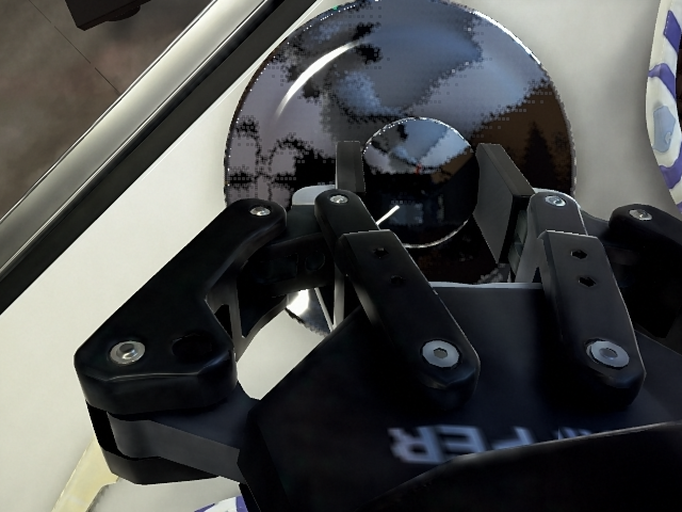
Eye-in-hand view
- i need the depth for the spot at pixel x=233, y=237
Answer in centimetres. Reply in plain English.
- Seen from the camera, the spot at pixel x=233, y=237 lies at a depth of 10.9 cm.
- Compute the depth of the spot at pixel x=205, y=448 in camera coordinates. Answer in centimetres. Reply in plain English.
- The distance from the camera to the spot at pixel x=205, y=448 is 8.0 cm.
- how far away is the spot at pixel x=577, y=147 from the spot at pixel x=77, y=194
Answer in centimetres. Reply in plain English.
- Taking depth into account, the spot at pixel x=77, y=194 and the spot at pixel x=577, y=147 are 23.5 cm apart.
